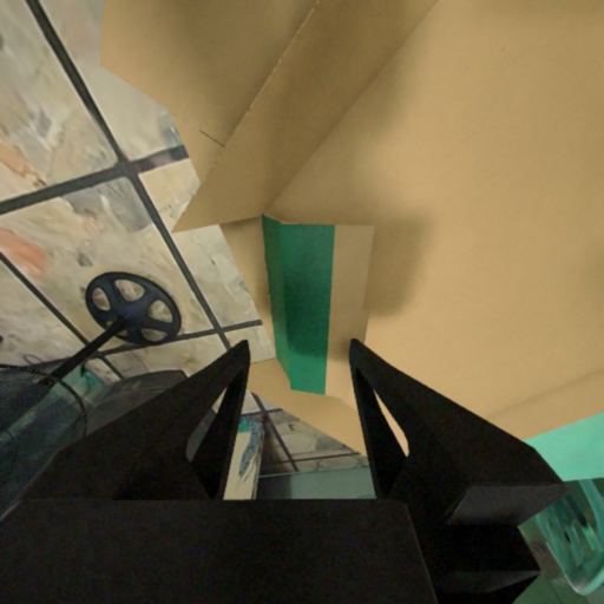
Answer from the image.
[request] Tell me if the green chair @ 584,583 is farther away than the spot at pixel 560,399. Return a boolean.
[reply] True
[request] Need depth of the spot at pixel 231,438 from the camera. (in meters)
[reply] 0.09 m.
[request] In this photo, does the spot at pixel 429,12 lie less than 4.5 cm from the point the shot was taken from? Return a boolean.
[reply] False
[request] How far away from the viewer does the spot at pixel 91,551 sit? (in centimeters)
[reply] 3 cm.
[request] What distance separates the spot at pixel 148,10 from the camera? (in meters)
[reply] 0.09 m.
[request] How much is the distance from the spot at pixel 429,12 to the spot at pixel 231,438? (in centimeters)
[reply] 20 cm.
